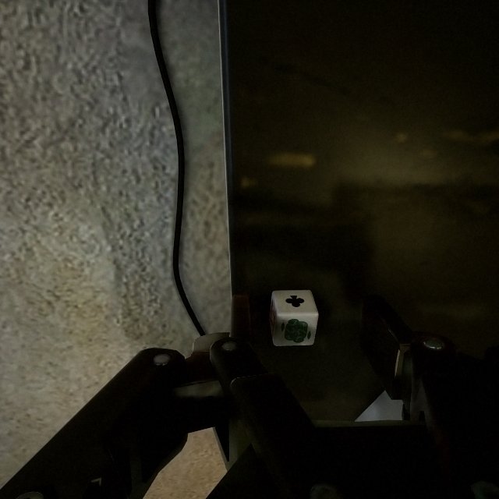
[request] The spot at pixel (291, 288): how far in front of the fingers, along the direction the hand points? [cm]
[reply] 0.6 cm.
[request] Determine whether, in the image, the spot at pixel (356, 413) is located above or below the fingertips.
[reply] The spot at pixel (356, 413) appears below the fingertips in the image.
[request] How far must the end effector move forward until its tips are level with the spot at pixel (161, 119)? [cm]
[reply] Around 40.3 cm forward.
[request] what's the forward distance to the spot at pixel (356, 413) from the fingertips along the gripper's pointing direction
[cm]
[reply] The spot at pixel (356, 413): 2.5 cm.
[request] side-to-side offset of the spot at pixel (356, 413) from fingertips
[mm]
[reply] Roughly 32 mm right for the spot at pixel (356, 413).
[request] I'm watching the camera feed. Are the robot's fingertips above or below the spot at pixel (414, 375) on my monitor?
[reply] In the picture, the robot's fingertips are above the spot at pixel (414, 375).
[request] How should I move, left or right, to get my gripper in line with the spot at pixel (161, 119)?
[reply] I'm going with left.
